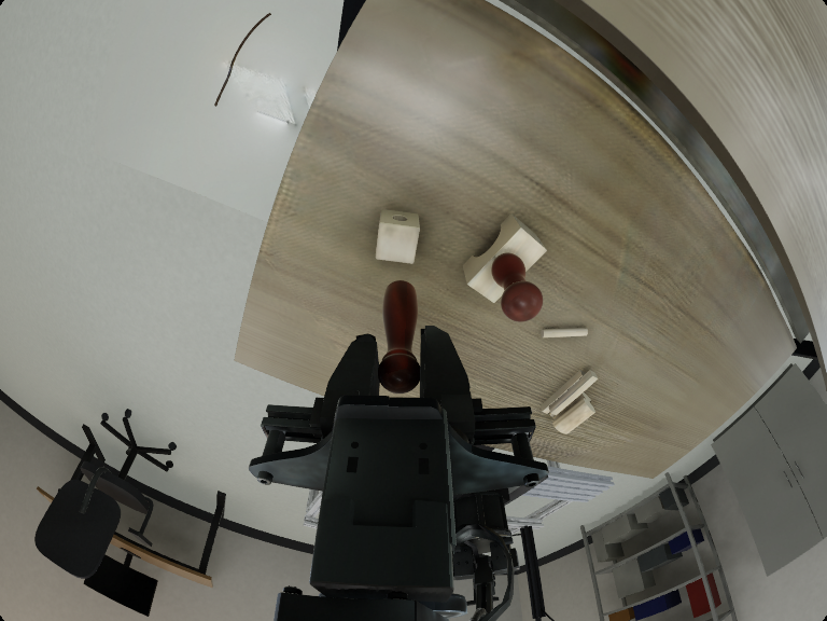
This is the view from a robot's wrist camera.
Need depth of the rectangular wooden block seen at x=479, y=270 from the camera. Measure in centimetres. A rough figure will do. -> Estimated at 26 cm.
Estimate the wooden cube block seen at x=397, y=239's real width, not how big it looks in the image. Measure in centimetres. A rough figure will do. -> Around 3 cm across.
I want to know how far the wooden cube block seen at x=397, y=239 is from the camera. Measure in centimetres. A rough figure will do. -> About 25 cm from the camera.
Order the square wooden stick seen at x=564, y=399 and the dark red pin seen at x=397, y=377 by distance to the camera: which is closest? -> The dark red pin is the nearer one.
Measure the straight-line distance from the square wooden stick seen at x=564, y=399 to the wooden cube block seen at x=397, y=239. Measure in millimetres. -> They're about 266 mm apart.
